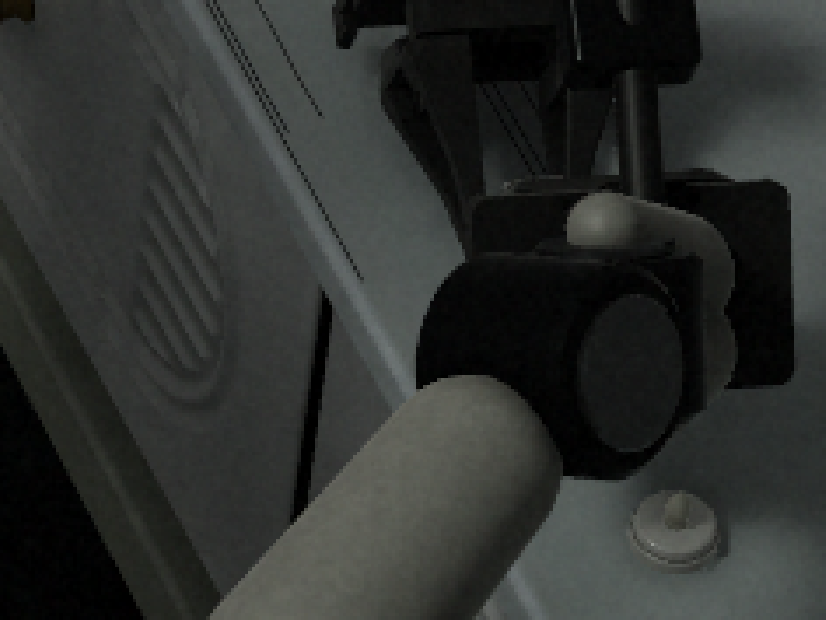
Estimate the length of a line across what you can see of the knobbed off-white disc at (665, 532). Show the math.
True size ≈ 3.1 cm
Endpoints: (626, 532), (721, 532)
Apparent size = 721 − 626 = 95 px
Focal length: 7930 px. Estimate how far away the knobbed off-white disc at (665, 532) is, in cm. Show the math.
Depth = focal length × true size ÷ apparent size = 7930 × 3.1 ÷ 95 = 258.8 cm
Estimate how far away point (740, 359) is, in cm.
249.6
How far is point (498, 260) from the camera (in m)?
2.329
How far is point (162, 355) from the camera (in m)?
2.930
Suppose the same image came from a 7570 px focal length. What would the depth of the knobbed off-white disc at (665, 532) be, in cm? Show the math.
Depth = focal length × true size ÷ apparent size = 7570 × 3.1 ÷ 95 = 247.0 cm
